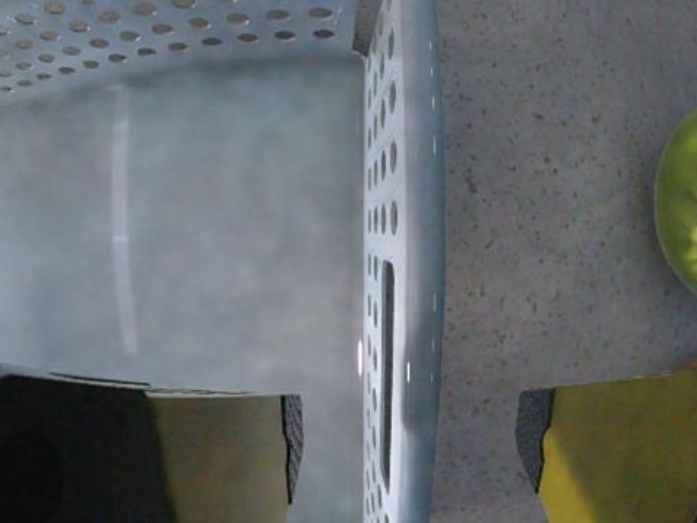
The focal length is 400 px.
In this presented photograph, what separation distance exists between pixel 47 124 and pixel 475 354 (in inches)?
9.35

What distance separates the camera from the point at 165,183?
16.0cm

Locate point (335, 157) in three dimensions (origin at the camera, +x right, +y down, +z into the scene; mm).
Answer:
(-5, -42, 159)

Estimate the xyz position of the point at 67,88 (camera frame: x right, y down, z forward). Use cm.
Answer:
(-13.9, -8.5, 15.3)

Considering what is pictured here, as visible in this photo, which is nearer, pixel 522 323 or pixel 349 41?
pixel 349 41

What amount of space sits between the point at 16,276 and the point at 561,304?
0.275 m

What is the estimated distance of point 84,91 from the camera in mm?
157

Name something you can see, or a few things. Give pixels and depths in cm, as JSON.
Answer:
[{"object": "white plastic basket", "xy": [211, 266], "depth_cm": 16.3}]

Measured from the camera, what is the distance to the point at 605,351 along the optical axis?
168 millimetres

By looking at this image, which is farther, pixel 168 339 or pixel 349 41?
pixel 168 339

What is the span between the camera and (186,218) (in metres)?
0.161

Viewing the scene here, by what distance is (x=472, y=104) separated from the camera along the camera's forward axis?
160 millimetres

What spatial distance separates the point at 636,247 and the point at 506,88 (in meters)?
0.101

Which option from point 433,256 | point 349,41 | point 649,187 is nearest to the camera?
point 433,256

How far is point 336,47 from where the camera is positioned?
145 millimetres

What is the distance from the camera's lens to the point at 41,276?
164 mm

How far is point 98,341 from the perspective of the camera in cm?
16.6

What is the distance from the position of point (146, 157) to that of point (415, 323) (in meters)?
0.143
